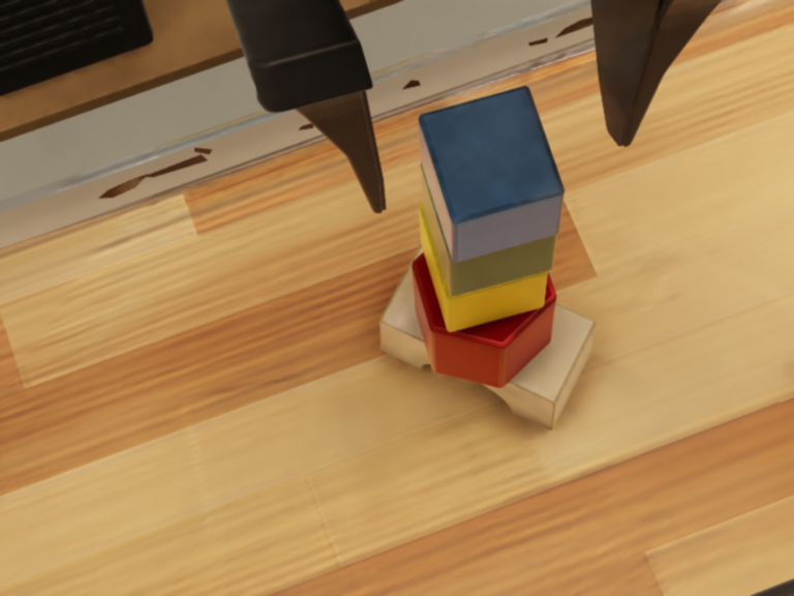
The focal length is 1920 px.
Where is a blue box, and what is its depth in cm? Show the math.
Position in the image: (460, 150)
Endpoints: (471, 100), (512, 247)
Span in the image = sqrt((512 - 471)**2 + (247 - 100)**2) = 153 px
Physical span ~ 3.9 cm
Distance = focal length * physical span / span in the image = 1920 * 3.9 / 153 = 48.9 cm
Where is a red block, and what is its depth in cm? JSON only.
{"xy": [479, 346], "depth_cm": 54.7}
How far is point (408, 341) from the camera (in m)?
0.594
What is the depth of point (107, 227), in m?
0.636
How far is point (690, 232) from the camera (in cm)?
62.8
